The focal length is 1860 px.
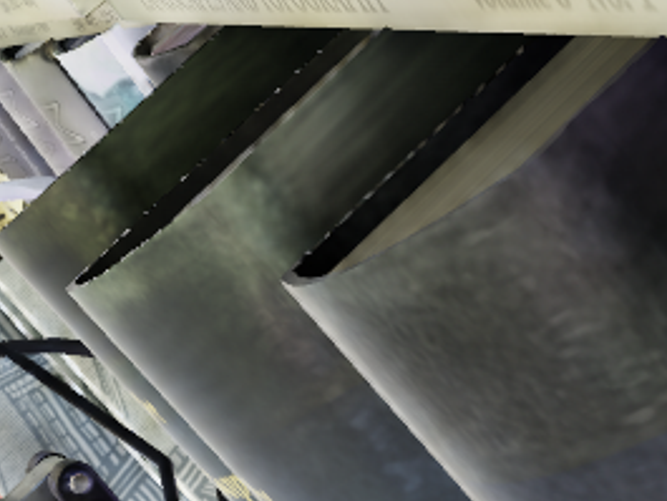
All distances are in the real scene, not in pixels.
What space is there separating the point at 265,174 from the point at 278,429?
29 mm

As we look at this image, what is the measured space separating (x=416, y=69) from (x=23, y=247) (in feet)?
0.26

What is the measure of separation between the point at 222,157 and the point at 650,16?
93mm

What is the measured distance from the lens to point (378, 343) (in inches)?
6.58

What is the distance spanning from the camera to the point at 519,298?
0.15 meters

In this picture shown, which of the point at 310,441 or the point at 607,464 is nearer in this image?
the point at 607,464

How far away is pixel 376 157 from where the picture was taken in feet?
0.63

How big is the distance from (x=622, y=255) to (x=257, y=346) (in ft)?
0.19

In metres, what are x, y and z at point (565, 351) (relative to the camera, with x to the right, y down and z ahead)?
(0.019, 0.008, 0.152)

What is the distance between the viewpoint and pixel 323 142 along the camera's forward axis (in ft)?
0.62

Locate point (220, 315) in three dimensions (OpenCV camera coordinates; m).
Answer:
(-0.012, 0.007, 0.194)

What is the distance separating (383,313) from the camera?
0.16 meters

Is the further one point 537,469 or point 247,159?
point 247,159

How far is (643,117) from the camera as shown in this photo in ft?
0.48

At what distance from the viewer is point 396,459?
194 mm

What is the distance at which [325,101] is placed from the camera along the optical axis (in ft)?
0.63

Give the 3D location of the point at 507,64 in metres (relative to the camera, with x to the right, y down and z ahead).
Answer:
(0.018, -0.019, 0.193)

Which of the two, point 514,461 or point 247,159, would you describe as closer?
point 514,461

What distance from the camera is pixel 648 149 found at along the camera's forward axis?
148mm

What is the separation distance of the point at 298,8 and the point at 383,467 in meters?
0.05
